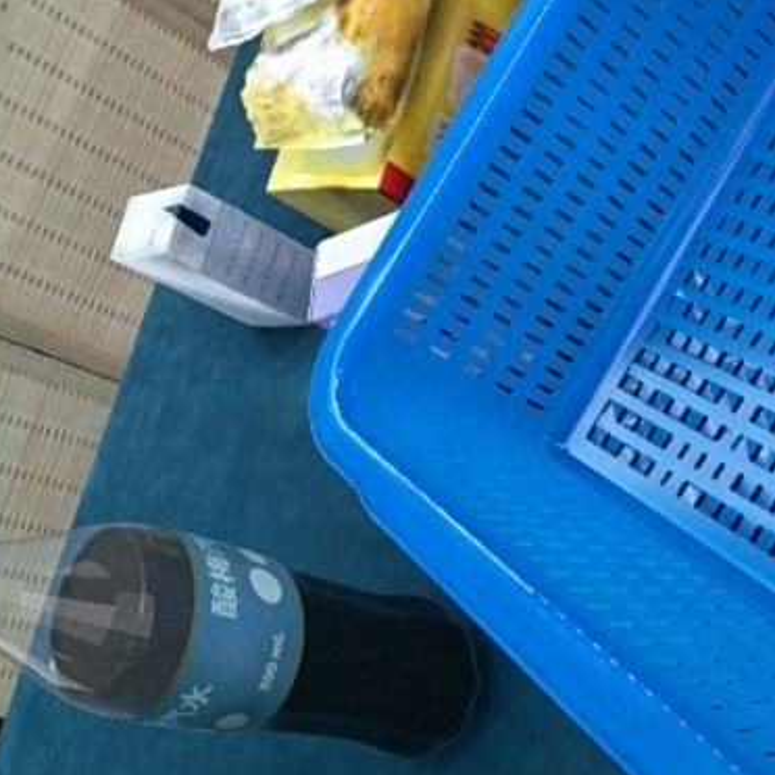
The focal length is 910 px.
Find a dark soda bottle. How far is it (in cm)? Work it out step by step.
Pixel: (107, 636)
Edges: (186, 728), (234, 546)
Size in pixels = √((234 - 186)² + (728 - 546)²) = 188 px
Actual size ≈ 5.9 cm
Distance from the camera = focal length · actual size / size in pixels = 910 · 5.9 / 188 = 28.6 cm
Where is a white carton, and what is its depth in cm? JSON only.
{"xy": [259, 284], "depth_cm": 51.0}
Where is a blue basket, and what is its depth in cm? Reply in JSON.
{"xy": [384, 401], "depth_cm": 34.5}
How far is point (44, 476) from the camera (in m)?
1.188
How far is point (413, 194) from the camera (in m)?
0.343
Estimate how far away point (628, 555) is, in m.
0.298
